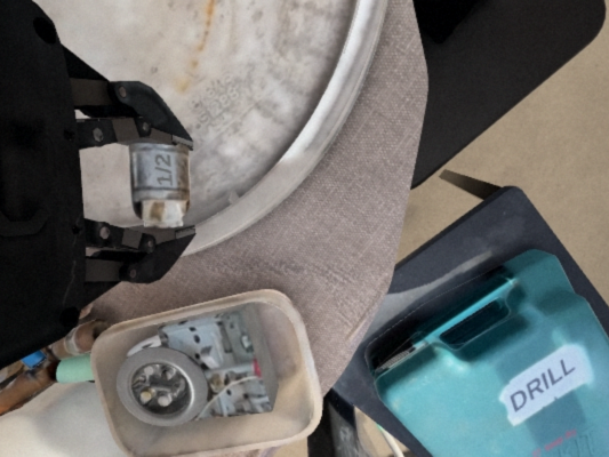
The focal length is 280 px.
<question>The silver metal cylinder at column 149, row 191 vs the teal tool case at column 475, row 384, which is nearer the lens?</question>
<answer>silver metal cylinder</answer>
<question>Compute the norm of the vector from the silver metal cylinder at column 149, row 191 to the point at column 67, row 257. Give it in mm. Number only.</question>
<answer>71</answer>
<question>Camera distance of the plastic box at column 254, row 429? Give it in mm. Number only.</question>
<answer>193</answer>
<question>How far off is the point at column 267, row 400 from whoever took this picture? Give it in mm. Number only.</question>
<answer>199</answer>
<question>Depth ordering question: the point at column 82, row 246 in front of the point at column 351, row 186 relative to the camera?</question>
<answer>Yes</answer>
